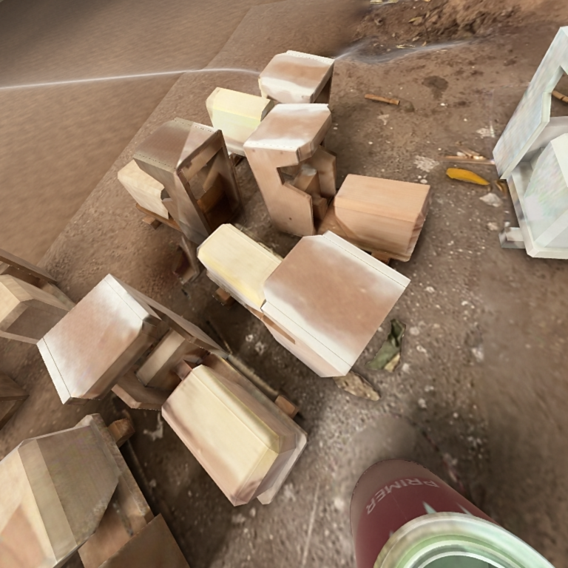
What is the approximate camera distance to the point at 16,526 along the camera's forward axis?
224mm

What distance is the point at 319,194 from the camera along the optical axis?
436mm

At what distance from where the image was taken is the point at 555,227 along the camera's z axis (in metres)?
0.30

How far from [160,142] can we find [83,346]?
271 millimetres

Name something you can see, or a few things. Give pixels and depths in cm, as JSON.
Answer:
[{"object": "flat brown leaf", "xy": [362, 390], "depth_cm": 30.8}, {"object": "unpainted wooden toy vehicle", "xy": [239, 418], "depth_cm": 22.9}, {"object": "torn green leaf", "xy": [390, 352], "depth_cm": 32.1}, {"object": "yellow leaf", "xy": [457, 172], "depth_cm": 42.7}]

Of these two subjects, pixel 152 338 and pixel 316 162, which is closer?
pixel 152 338

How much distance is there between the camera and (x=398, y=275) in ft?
0.65

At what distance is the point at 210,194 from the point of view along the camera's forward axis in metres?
0.42

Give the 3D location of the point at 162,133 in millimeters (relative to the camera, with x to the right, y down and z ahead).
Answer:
(-169, -209, 335)

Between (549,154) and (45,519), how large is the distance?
699 mm

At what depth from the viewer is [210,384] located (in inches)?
10.02

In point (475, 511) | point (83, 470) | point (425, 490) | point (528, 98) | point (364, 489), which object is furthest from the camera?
point (528, 98)

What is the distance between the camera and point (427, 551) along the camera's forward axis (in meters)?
0.14

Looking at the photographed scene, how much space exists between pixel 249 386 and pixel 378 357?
0.570ft

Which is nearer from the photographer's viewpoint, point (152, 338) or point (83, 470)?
point (152, 338)

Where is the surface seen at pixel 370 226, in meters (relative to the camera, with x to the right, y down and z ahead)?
(0.122, -0.080, 0.338)

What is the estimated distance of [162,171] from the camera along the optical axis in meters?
0.31

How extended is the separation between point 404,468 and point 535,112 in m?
0.49
